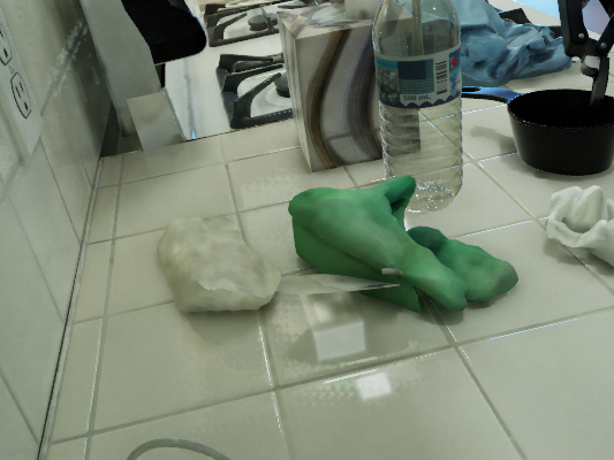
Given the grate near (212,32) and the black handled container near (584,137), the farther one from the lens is the grate.
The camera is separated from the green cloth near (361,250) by 0.41 meters.
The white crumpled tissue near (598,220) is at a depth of 0.43 meters.
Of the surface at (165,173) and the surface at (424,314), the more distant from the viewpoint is the surface at (165,173).
